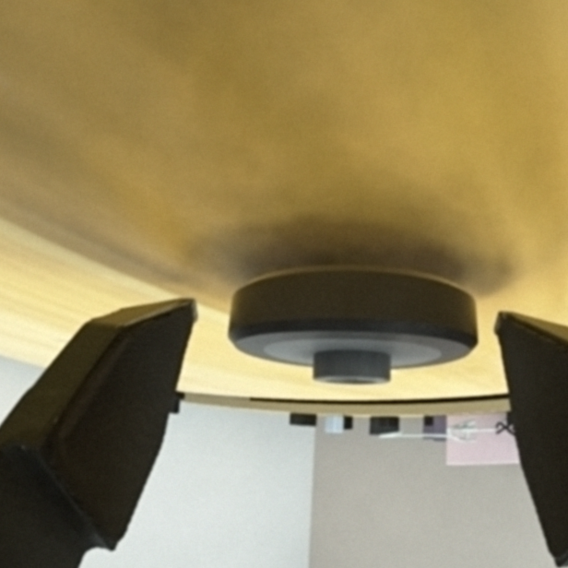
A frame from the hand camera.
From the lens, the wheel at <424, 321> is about 2 in away.
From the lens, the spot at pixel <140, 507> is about 40 in away.
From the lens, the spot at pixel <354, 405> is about 33 in away.
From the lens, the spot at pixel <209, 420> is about 52 in away.
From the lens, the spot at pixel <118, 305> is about 5 in away.
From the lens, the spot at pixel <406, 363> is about 3 in away.
